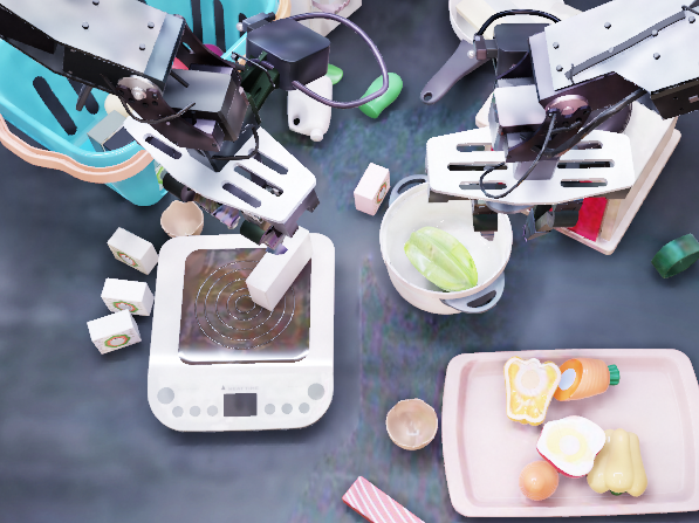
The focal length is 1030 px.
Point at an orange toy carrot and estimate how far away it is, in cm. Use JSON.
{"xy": [595, 382], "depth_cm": 87.1}
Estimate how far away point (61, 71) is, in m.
0.616
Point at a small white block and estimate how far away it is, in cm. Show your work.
Pixel: (102, 331)
Opposite edges: (91, 339), (136, 324)
Size in the image = sqrt((136 - 91)^2 + (339 - 324)^2) = 47 px
Real size: about 4.0 cm
Distance = focal length * real size / size in the image = 1030 * 4.0 / 47 = 87.7 cm
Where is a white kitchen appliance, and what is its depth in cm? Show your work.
Pixel: (283, 378)
Opposite edges: (152, 332), (333, 332)
Size in the image = 333 - 152 = 181 px
Real size: about 15.6 cm
Distance = focal length * real size / size in the image = 1030 * 15.6 / 181 = 88.8 cm
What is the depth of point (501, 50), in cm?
73.7
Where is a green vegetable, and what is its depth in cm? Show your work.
Pixel: (434, 256)
Opposite edges: (426, 277), (461, 242)
Size in the image = sqrt((461 - 426)^2 + (277 - 242)^2) = 49 px
Real size: about 4.6 cm
Distance = focal length * real size / size in the image = 1030 * 4.6 / 49 = 96.7 cm
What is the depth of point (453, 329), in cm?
92.8
